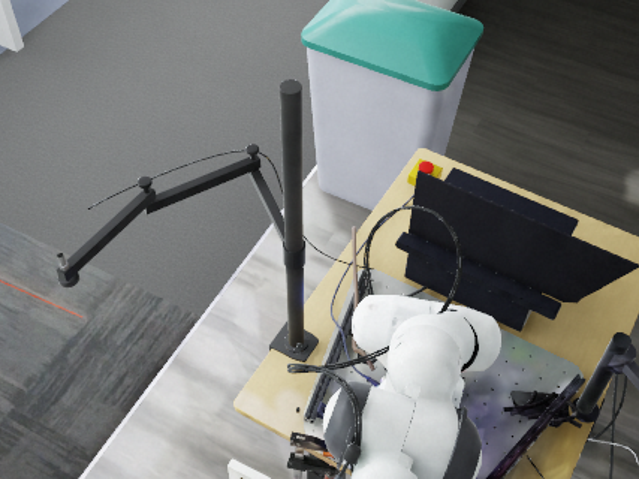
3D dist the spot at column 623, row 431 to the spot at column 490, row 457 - 1.22 m
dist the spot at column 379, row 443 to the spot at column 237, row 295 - 1.99 m
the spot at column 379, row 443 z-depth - 1.06 m
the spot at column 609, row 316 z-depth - 1.90 m
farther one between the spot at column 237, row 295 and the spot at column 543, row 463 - the spot at column 237, row 295
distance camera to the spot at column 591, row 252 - 1.59 m
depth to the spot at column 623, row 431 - 2.69 m
